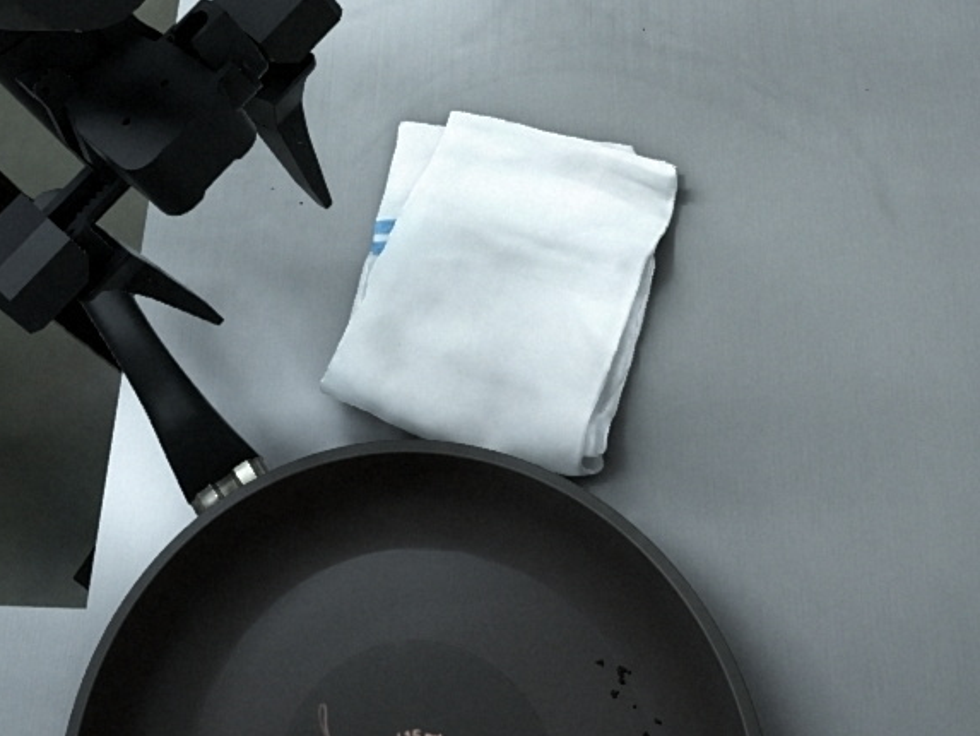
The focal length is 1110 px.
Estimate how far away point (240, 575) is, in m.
0.572
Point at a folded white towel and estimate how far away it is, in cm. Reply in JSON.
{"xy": [484, 320], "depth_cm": 59.1}
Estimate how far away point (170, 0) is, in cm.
197.2
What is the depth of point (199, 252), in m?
0.671
